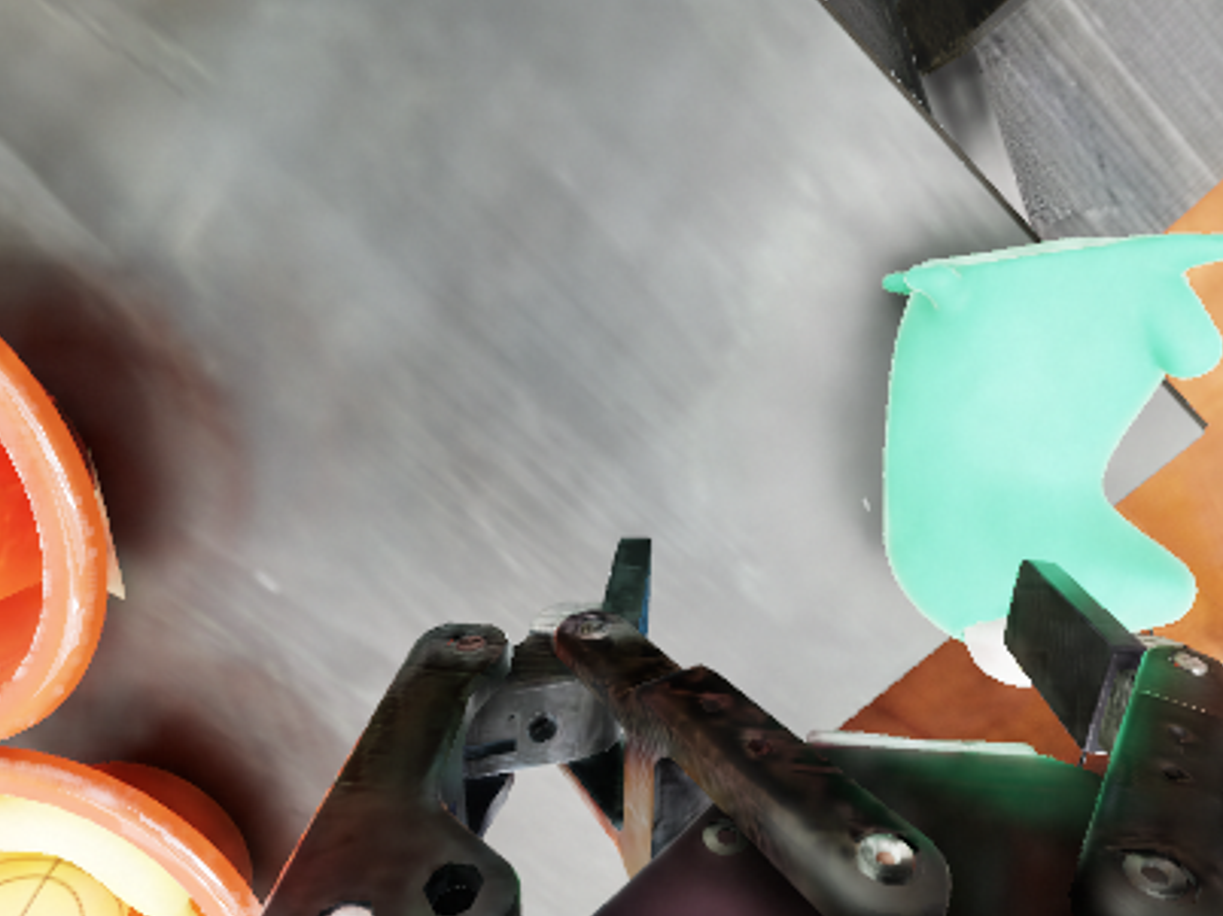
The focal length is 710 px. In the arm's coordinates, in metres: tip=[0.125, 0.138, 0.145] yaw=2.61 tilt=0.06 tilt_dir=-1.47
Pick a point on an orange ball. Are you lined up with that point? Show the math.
Orange ball: pixel (13, 914)
Going straight down, the gripper lands at: (788, 469)
Offset right in the picture ~ -0.273 m
Offset up in the picture ~ -0.179 m
Picture right, in the arm's axes = (cos(yaw), sin(yaw)) = (cos(2.61), sin(2.61)) = (-0.862, 0.507)
Picture up, in the arm's axes = (-sin(yaw), cos(yaw)) = (-0.507, -0.862)
Move = offset right * picture right + offset up * picture up = -0.273 * (-0.862, 0.507) + (-0.179) * (-0.507, -0.862) = (0.326, 0.016) m
New position = tip + move = (0.125, 0.138) + (0.326, 0.016) = (0.451, 0.154) m
Distance to move = sqrt(0.326**2 + 0.016**2) = 0.326 m
Lined up (within 0.02 m)? 0.326 >= 0.02, so no
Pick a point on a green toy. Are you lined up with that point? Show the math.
Green toy: pixel (1048, 366)
Going straight down, the gripper lands at: (788, 469)
Offset right in the picture ~ 0.052 m
Offset up in the picture ~ 0.047 m
Picture right, in the arm's axes = (cos(yaw), sin(yaw)) = (cos(2.61), sin(2.61)) = (-0.862, 0.507)
Picture up, in the arm's axes = (-sin(yaw), cos(yaw)) = (-0.507, -0.862)
Move = offset right * picture right + offset up * picture up = 0.052 * (-0.862, 0.507) + 0.047 * (-0.507, -0.862) = (-0.069, -0.014) m
New position = tip + move = (0.125, 0.138) + (-0.069, -0.014) = (0.056, 0.124) m
Distance to move = sqrt((-0.069)**2 + (-0.014)**2) = 0.070 m
Lined up (within 0.02 m)? 0.070 >= 0.02, so no
